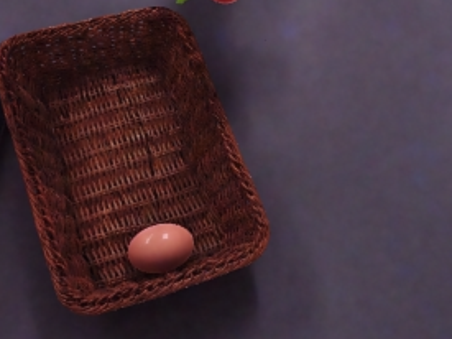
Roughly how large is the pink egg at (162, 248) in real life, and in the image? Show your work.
Real span ≈ 5.9 cm
Edge pixels: (128, 248), (193, 248)
Apparent span = 193 - 128 = 65 px
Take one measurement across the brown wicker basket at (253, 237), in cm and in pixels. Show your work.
Real span ≈ 19.7 cm
Edge pixels: (24, 184), (229, 124)
Apparent span = √((229 - 24)² + (184 - 124)²) = 214 px
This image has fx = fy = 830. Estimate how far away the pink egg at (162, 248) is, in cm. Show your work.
Distance = focal length × real span / apparent span = 830 × 5.9 / 65 = 75.3 cm
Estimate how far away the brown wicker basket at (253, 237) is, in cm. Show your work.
Distance = focal length × real span / apparent span = 830 × 19.7 / 214 = 76.4 cm
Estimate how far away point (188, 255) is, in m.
0.758
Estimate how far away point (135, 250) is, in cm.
74.3
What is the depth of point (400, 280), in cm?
83.6
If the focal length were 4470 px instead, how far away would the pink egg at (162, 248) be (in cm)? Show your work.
Distance = focal length × real span / apparent span = 4470 × 5.9 / 65 = 405.7 cm
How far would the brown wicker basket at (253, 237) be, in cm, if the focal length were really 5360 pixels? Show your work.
Distance = focal length × real span / apparent span = 5360 × 19.7 / 214 = 493.4 cm
